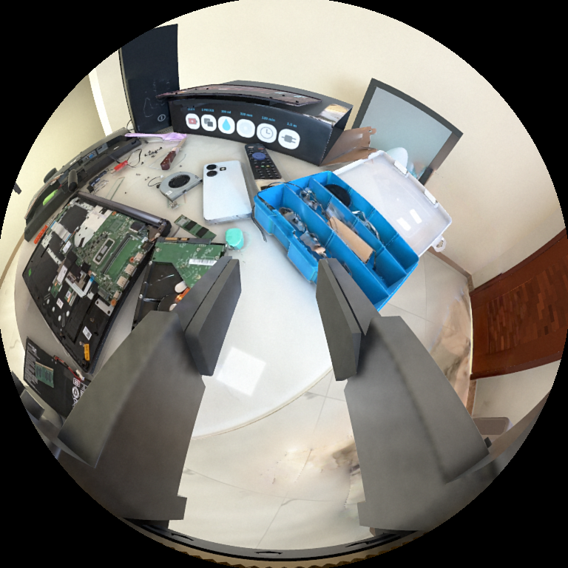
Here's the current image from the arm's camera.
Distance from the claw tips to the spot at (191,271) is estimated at 17.4cm.
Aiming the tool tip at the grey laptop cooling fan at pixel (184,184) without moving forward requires 18.0cm left and 5.5cm up.
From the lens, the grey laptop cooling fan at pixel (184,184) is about 29.9cm away.
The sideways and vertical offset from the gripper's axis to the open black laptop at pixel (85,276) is 30.1cm left and 4.6cm down.
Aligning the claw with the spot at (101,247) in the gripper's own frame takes 28.4cm left and 1.5cm down.
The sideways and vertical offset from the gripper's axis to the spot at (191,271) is 10.6cm left and 5.3cm down.
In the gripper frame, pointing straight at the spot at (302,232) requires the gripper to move down.
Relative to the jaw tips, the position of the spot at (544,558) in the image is lower.
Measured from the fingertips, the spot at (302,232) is 22.3cm away.
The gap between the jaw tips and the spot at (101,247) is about 32.1cm.
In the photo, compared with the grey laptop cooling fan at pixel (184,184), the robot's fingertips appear lower.
